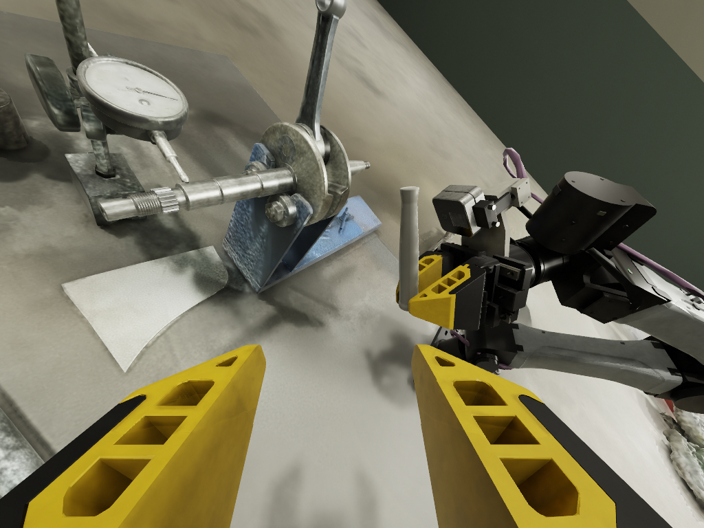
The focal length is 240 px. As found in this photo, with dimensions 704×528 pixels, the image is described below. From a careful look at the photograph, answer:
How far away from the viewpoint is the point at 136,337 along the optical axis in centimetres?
26.6

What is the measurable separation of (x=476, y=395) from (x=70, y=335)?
0.360 metres

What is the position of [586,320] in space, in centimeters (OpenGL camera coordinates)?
(114.2, -27.3, -119.2)

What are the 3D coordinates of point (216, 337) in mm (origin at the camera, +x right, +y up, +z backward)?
(-171, -93, -309)

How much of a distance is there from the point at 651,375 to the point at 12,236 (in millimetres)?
788

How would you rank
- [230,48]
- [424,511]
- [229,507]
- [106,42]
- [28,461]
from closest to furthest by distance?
1. [229,507]
2. [28,461]
3. [424,511]
4. [106,42]
5. [230,48]

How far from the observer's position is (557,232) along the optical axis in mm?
234

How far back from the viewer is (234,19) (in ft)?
2.410

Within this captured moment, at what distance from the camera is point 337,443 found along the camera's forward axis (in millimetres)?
327

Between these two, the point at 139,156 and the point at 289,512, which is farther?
the point at 139,156

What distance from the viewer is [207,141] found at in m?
0.454

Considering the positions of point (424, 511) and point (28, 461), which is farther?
point (424, 511)

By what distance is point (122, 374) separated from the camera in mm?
249

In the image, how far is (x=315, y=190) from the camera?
218 millimetres

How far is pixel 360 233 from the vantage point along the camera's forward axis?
1.680 feet

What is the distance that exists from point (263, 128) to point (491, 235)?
1.791ft

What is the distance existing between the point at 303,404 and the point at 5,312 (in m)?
0.310
